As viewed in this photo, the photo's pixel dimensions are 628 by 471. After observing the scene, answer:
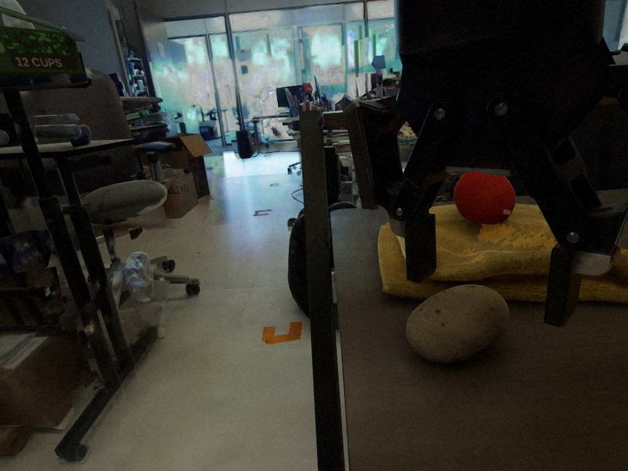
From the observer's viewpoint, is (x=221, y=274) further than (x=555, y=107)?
Yes

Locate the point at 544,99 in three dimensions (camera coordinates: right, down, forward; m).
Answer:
(0.085, -0.050, 0.130)

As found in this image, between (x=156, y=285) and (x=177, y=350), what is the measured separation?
643 millimetres

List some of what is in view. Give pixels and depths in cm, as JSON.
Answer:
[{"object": "tan potato toy", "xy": [468, 330], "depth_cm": 18.3}, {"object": "red tomato plush", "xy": [474, 192], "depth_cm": 31.3}]

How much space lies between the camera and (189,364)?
1.277m

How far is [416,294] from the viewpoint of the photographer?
10.06 inches

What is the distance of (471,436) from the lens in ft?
0.511

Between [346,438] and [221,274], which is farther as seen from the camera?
[221,274]

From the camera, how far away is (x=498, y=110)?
13.6cm

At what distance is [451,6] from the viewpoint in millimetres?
119

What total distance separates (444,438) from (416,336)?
0.165ft

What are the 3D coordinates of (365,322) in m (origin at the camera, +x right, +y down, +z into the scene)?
(0.035, 0.059, 0.241)

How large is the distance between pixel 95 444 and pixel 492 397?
1184 mm

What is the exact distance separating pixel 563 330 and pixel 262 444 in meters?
0.937

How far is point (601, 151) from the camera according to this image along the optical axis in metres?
1.179

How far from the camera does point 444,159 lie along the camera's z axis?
16.8 cm

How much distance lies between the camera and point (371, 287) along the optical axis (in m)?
0.284

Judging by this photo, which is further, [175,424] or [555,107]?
[175,424]
